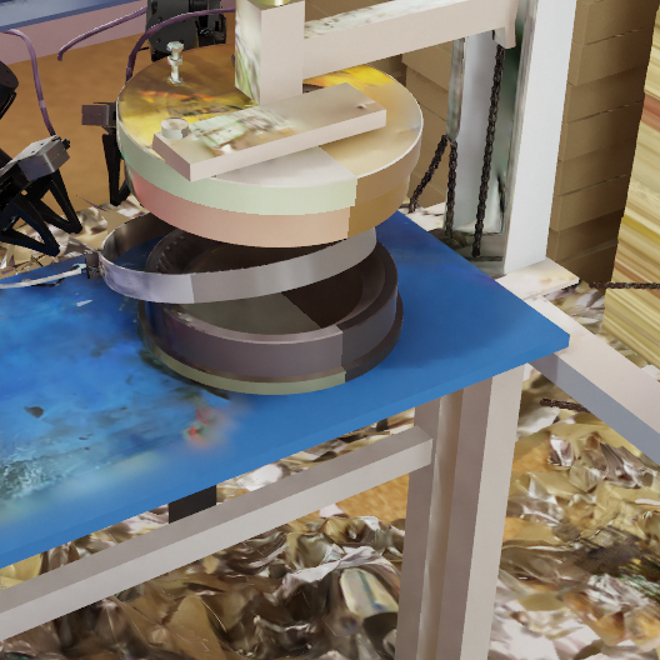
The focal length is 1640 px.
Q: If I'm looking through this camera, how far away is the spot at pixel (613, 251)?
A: Approximately 3.48 meters
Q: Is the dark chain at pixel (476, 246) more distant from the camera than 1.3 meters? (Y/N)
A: Y
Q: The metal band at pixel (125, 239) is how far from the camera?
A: Approximately 1.88 meters
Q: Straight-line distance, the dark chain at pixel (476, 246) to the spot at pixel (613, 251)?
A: Approximately 1.60 meters
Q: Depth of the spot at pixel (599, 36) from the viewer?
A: Approximately 3.12 meters
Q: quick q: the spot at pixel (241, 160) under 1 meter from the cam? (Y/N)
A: N
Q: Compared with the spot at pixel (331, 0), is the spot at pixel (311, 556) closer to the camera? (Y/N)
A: Y
